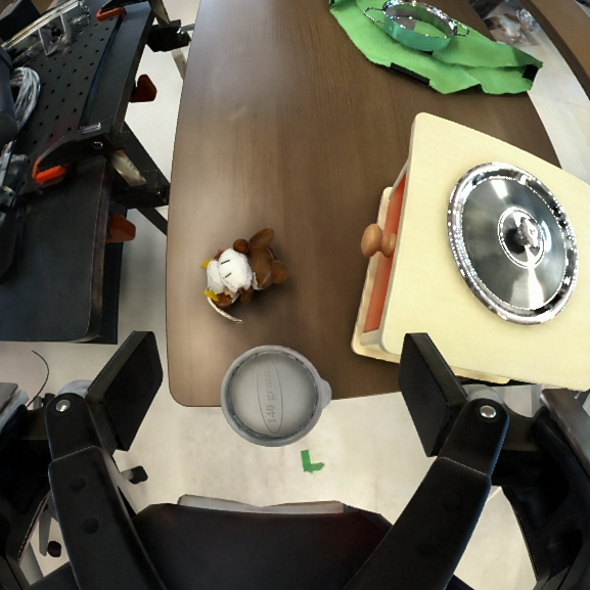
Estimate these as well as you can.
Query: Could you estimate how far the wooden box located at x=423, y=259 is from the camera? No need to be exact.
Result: about 16 centimeters
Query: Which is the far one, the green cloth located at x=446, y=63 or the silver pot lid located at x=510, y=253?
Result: the green cloth
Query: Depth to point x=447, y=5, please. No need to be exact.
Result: about 34 centimeters
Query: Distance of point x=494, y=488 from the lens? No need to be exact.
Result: about 73 centimeters
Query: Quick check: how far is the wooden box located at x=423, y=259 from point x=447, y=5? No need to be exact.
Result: about 51 centimeters
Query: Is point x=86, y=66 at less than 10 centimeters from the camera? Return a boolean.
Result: false
